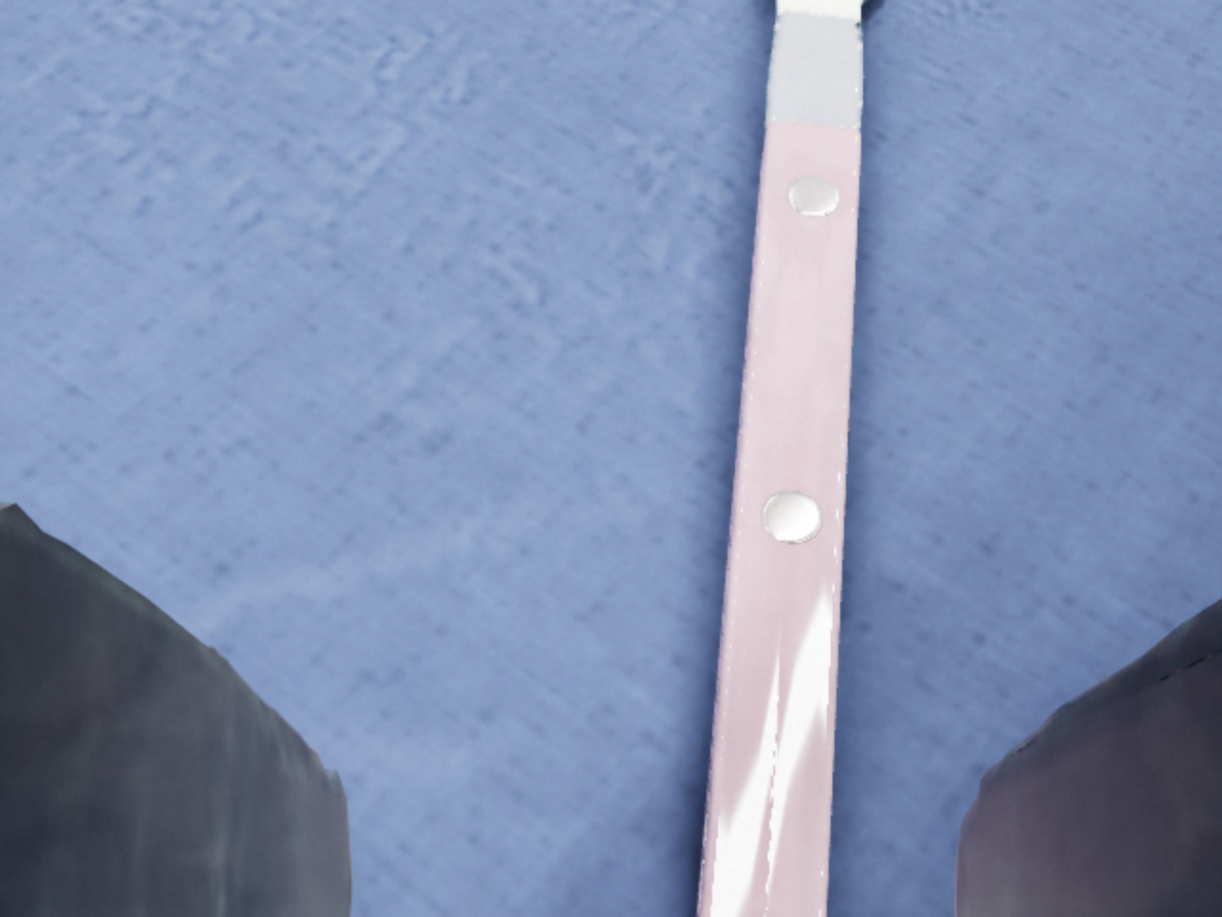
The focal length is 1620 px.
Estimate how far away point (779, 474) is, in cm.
17.2
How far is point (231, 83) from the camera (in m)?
0.218
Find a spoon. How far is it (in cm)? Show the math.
Pixel: (806, 362)
Edge pixels: (737, 455), (845, 462)
Apparent size = sqrt((845 - 737)^2 + (462 - 455)^2) = 108 px
Actual size: about 1.2 cm
Depth = focal length * actual size / apparent size = 1620 * 1.2 / 108 = 18.0 cm
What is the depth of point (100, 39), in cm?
22.1
